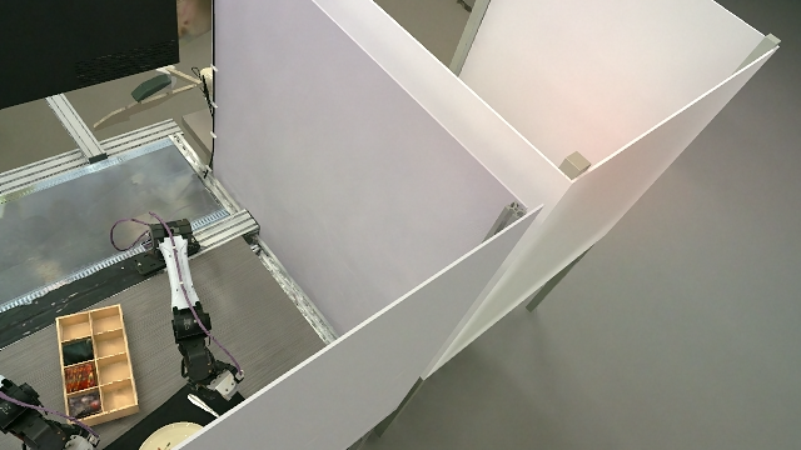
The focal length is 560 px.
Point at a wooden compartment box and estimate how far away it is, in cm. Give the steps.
Position in the image: (109, 370)
Edge pixels: (85, 311), (105, 422)
Size in the image = sqrt((105 - 85)^2 + (422 - 311)^2) = 113 px
True size ≈ 31.8 cm
Depth = focal length * true size / size in the image = 560 * 31.8 / 113 = 157.6 cm
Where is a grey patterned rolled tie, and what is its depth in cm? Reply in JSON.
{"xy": [85, 406], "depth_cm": 142.4}
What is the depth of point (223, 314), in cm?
172.9
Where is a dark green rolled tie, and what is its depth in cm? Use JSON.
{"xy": [81, 348], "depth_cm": 150.2}
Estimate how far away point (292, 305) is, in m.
1.807
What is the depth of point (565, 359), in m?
2.867
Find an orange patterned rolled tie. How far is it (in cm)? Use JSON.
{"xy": [76, 376], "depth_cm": 144.9}
